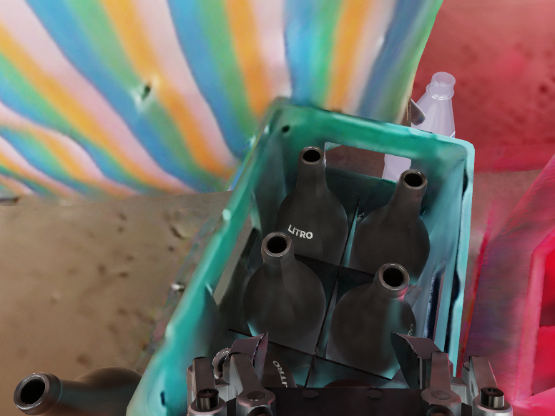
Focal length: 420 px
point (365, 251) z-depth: 47 cm.
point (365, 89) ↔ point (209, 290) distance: 22 cm.
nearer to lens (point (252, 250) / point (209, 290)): Point (209, 290).
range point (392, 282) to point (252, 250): 16 cm.
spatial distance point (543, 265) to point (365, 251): 19 cm.
